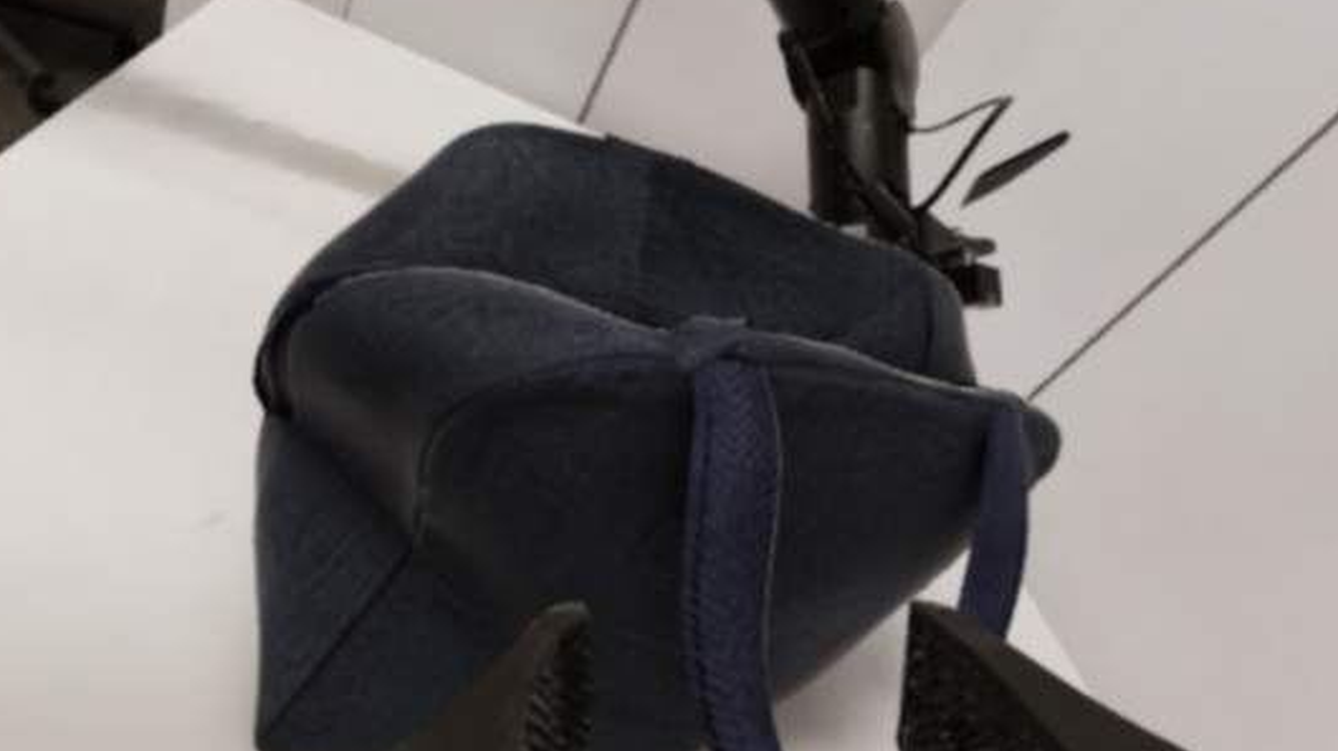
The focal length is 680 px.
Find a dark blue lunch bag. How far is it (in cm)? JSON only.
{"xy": [694, 408], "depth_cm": 13.9}
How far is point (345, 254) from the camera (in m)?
0.157
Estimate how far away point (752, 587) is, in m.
0.132
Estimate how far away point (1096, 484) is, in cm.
44.8
